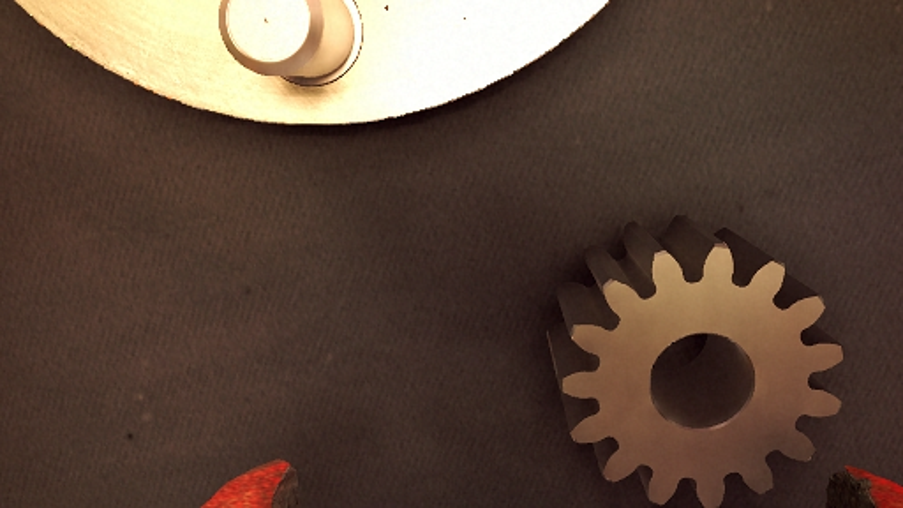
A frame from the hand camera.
(1) Does point [14, 113] lie closer than 200 millimetres to the tips of the claw? (yes/no)
Solution: Yes
(2) Left or right: which way must the jaws travel to line up with the planetary gear?
Solution: Right, that's it.
(3) Compute the distance along the gripper's forward axis from the finger tips to point [304, 367].
Solution: 50 millimetres forward.
(4) the depth at the planetary gear?
Solution: It's roughly 122 millimetres from the lens.
(5) Lateral offset, tool tip to point [304, 367]?
Solution: My estimate is 42 millimetres to the left.
(6) What's the straight-line gap from fingertip to point [321, 380]?
Solution: Estimated at 63 millimetres.
